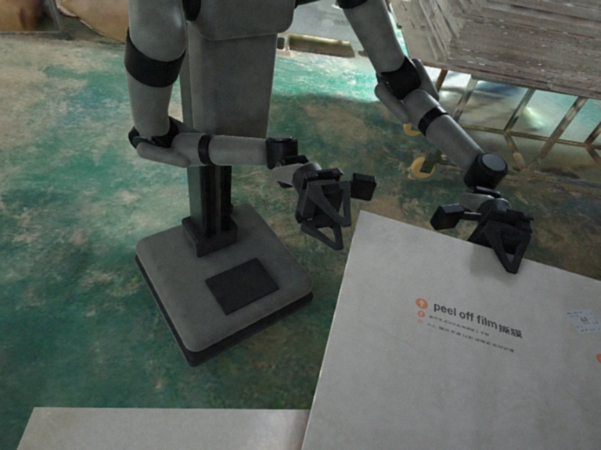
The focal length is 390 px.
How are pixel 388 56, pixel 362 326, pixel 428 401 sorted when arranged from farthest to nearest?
pixel 388 56 > pixel 362 326 > pixel 428 401

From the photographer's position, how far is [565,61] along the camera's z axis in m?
1.55

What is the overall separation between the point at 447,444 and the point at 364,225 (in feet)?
1.01

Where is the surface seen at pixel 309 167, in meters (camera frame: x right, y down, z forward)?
(0.015, -0.095, 0.641)

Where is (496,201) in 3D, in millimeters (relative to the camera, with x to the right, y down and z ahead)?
(335, -41, 661)

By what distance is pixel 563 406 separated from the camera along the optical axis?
17.52 inches

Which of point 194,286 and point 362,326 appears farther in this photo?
point 194,286

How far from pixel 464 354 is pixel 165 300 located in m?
0.98

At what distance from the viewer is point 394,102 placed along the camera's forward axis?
0.84m

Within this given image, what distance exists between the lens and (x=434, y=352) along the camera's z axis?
1.536ft

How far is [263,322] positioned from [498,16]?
4.654 ft

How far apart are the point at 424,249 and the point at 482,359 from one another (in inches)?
6.86

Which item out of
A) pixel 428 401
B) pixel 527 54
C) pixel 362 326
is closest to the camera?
pixel 428 401

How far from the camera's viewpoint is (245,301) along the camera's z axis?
4.028 feet

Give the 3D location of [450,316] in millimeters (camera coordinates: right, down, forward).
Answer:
(197, 121, 508)

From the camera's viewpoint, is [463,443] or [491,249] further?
[491,249]

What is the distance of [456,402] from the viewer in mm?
430

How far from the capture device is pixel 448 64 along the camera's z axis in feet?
5.29

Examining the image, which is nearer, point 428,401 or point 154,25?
point 428,401

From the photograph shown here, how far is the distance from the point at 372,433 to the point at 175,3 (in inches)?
25.28

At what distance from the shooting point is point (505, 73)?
5.201 feet

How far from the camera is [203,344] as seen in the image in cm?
115.0

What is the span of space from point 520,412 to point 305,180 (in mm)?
403
